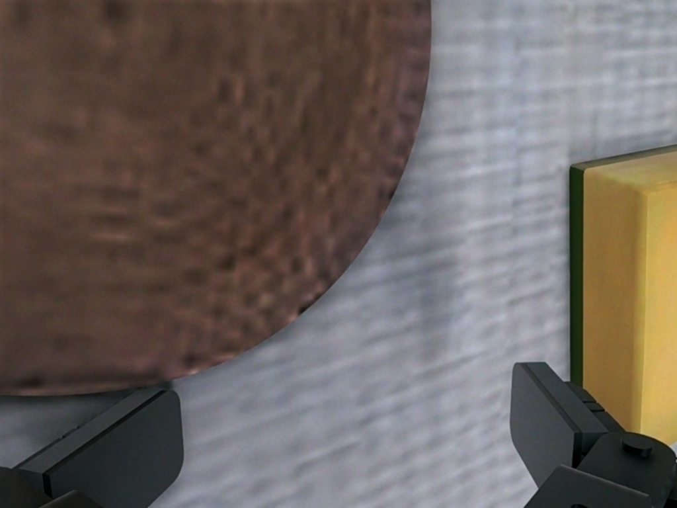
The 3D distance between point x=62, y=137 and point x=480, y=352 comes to 13.3 centimetres.
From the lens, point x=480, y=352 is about 18.3 centimetres away.
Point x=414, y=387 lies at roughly 17.2 centimetres from the camera.
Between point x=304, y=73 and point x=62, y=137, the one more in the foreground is point x=62, y=137.
